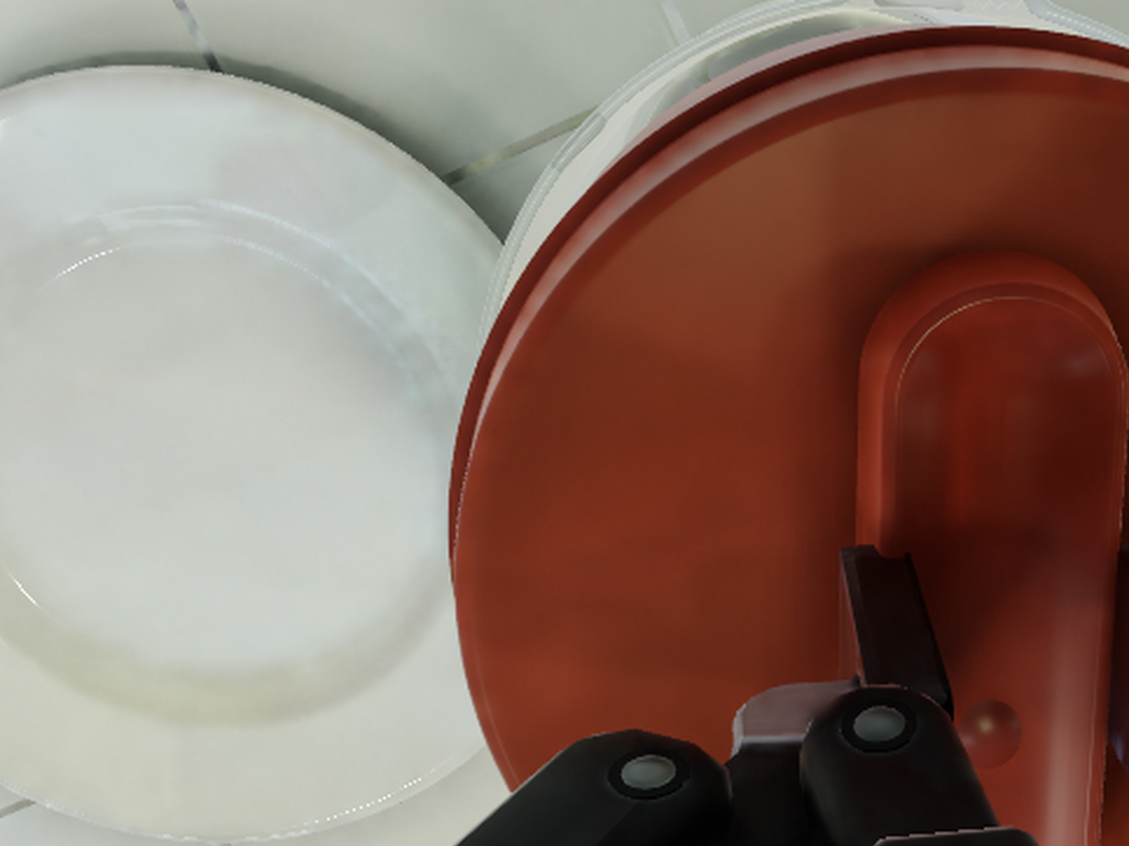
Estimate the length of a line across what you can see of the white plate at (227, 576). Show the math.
True size ≈ 20.9 cm
Edges: (117, 829), (146, 65)
Apparent size = sqrt((146 - 117)^2 + (829 - 65)^2) = 765 px
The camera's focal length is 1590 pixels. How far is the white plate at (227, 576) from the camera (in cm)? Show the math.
Distance from the camera = focal length * true size / apparent size = 1590 * 20.9 / 765 = 43.4 cm
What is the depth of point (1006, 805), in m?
0.176
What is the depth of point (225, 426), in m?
0.422
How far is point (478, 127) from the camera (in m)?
0.408
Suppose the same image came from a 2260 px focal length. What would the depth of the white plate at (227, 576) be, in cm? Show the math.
Distance from the camera = focal length * true size / apparent size = 2260 * 20.9 / 765 = 61.7 cm
